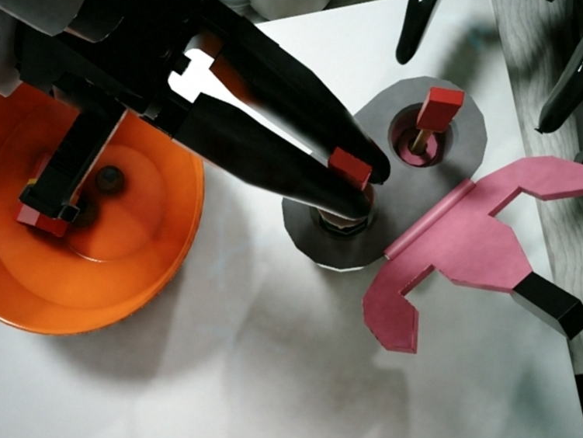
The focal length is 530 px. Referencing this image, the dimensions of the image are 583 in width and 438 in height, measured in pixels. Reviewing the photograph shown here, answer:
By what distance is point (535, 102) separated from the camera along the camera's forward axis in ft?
1.189

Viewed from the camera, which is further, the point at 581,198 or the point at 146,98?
the point at 581,198

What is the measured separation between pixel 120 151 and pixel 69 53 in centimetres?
23.2

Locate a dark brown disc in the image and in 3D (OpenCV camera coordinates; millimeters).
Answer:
[108, 174], at (-116, -28, 339)

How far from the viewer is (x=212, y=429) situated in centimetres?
32.8

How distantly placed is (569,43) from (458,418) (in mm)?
252

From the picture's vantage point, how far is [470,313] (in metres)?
0.321

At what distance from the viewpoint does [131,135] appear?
1.117ft

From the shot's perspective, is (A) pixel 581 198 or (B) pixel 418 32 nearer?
(B) pixel 418 32

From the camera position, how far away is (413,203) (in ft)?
0.818

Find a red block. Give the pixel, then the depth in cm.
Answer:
(343,159), 15.2 cm

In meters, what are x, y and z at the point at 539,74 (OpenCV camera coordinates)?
(0.170, -0.099, 0.364)

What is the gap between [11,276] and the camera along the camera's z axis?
31.6cm

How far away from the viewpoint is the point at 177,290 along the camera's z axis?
1.112 ft

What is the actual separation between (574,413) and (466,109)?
193mm

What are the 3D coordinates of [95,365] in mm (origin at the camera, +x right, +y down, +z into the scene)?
(-124, 93, 339)

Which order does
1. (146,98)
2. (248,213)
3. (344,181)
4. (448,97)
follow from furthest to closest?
(248,213), (448,97), (344,181), (146,98)

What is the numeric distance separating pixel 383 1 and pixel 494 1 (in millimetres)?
87

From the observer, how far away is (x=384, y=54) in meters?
0.343
